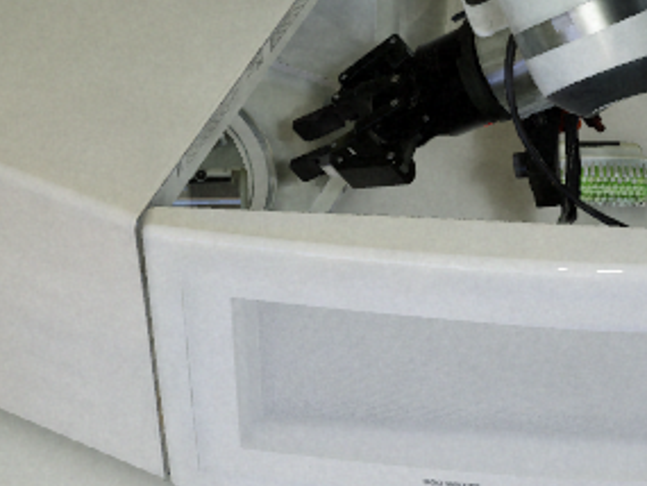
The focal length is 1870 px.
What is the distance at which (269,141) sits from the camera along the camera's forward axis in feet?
5.207

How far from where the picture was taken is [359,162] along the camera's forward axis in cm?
137.7

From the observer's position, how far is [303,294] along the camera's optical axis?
120.6 centimetres

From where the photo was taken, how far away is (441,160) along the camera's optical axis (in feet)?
5.380

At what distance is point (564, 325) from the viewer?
1.200 metres

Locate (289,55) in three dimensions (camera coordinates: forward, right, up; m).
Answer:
(1.607, -0.029, 0.161)

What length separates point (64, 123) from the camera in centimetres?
124.5

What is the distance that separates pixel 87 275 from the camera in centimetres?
125.9

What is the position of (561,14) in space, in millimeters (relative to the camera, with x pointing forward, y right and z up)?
(1202, 154, 147)

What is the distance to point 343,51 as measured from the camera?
1.573 meters

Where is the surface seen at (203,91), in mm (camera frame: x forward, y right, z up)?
(1265, -81, 102)

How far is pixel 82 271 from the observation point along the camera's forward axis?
125.8 centimetres
